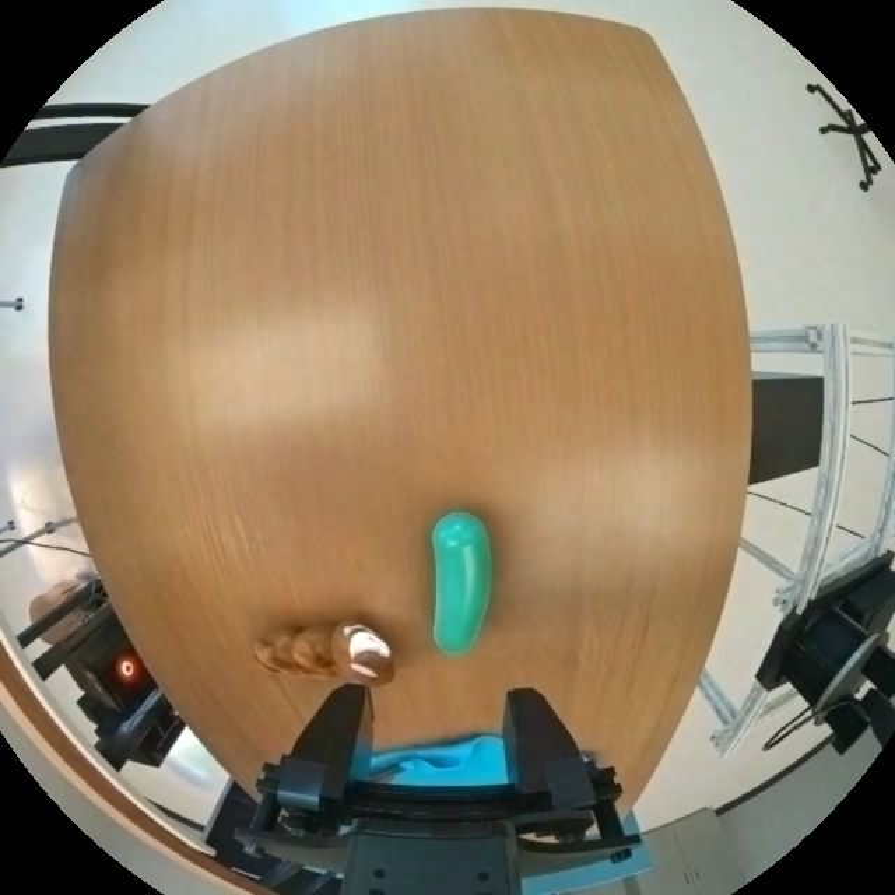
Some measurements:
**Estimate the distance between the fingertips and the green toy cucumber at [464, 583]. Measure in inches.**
About 2 inches

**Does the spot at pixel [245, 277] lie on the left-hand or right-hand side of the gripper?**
Left

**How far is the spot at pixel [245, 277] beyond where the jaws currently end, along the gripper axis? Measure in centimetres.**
About 6 centimetres

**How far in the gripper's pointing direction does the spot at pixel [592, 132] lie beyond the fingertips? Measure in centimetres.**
About 6 centimetres

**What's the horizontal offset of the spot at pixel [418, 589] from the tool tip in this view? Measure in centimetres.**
1 centimetre to the left

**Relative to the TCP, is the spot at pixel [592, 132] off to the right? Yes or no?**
Yes

